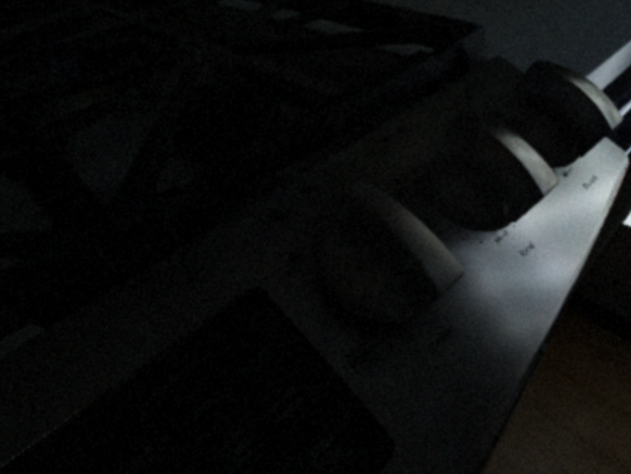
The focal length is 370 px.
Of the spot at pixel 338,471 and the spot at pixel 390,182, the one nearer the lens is the spot at pixel 338,471.
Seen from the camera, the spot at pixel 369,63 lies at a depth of 34.8 cm.
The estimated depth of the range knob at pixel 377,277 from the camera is 13.9 cm.
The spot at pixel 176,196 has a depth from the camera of 16.6 cm.
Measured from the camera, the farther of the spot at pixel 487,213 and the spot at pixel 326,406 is the spot at pixel 487,213.
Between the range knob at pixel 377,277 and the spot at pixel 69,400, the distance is 11.4 cm.
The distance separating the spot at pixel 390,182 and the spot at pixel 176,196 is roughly 10.1 cm.
